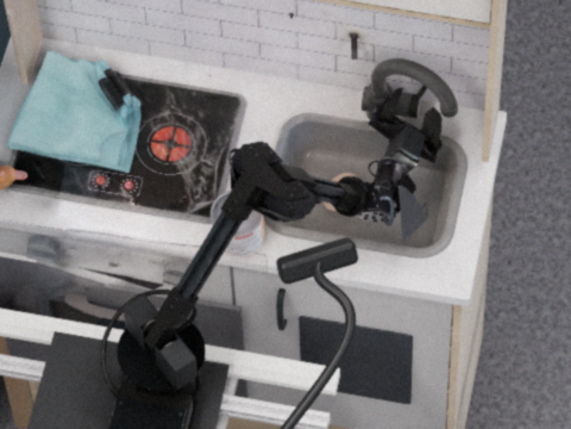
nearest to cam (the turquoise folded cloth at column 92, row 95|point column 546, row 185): turquoise folded cloth at column 92, row 95
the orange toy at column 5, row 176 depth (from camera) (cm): 357
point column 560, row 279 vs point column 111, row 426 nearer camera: point column 111, row 426
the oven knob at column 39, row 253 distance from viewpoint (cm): 361
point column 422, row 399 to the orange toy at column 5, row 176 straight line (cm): 65
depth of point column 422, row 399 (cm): 378
